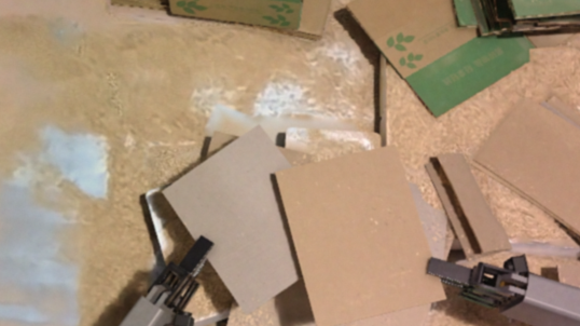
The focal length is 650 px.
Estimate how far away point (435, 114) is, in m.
1.148
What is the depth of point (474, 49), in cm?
119.4
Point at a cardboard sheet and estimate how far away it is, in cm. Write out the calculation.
Position in the image: (208, 193)
Opposite edges: (211, 156), (296, 281)
Size in the image = sqrt((296 - 211)^2 + (281 - 156)^2) = 151 px
Actual size ≈ 23.1 cm
Distance from the camera = focal length * actual size / size in the image = 650 * 23.1 / 151 = 99.4 cm
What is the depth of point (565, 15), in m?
1.105
